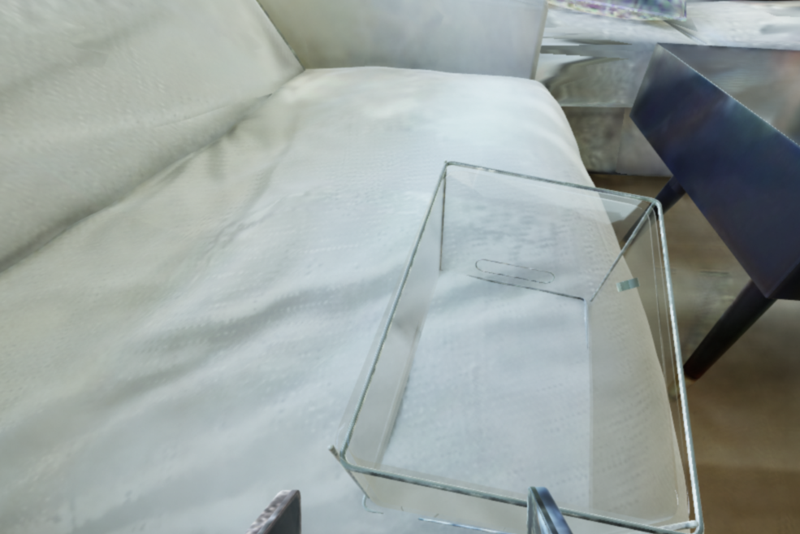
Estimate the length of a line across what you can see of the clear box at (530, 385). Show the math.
Physical span ≈ 20.3 cm
Opposite edges: (509, 532), (561, 181)
Span in pixels = √((561 - 509)² + (532 - 181)²) = 355 px
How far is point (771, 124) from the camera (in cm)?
48.5
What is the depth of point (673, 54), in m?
0.72
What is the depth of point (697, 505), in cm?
14.7
